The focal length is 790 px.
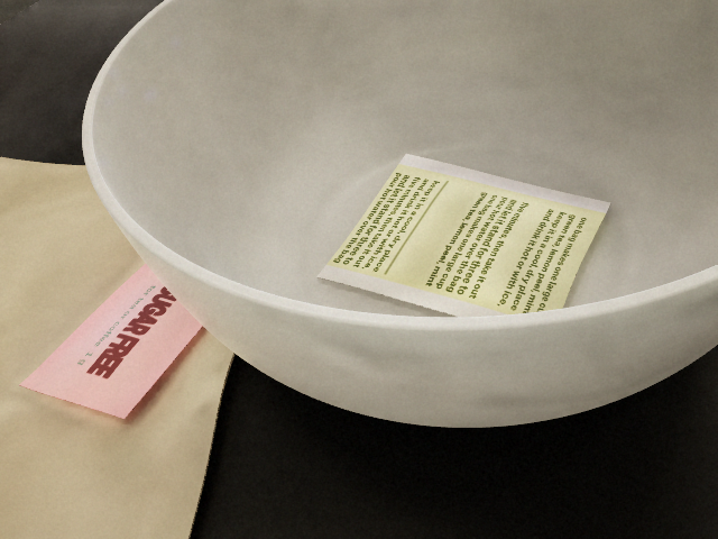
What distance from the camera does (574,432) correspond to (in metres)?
0.178

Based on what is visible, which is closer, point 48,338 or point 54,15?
point 48,338

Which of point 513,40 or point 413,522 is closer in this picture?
point 413,522

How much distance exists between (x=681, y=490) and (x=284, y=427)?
0.089 metres

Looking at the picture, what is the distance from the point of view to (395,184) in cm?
23.5

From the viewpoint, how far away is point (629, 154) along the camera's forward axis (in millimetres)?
228

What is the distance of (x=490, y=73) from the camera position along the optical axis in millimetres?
254

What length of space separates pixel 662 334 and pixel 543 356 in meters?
0.020

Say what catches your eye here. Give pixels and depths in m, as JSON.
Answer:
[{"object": "pink sweetener packet", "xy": [126, 359], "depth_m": 0.204}, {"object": "yellow paper packet", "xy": [461, 252], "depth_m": 0.209}]

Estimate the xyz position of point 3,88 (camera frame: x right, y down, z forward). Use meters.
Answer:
(-0.147, -0.075, 0.326)

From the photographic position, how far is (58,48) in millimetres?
345

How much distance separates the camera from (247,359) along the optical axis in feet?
0.523

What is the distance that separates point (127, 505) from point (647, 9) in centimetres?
19.2

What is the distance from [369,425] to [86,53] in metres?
0.233

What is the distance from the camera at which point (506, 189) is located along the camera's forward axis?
228mm

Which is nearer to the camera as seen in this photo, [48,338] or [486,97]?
[48,338]

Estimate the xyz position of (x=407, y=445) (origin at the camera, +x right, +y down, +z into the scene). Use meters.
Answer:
(0.011, 0.040, 0.181)

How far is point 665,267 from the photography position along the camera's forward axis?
0.197 m
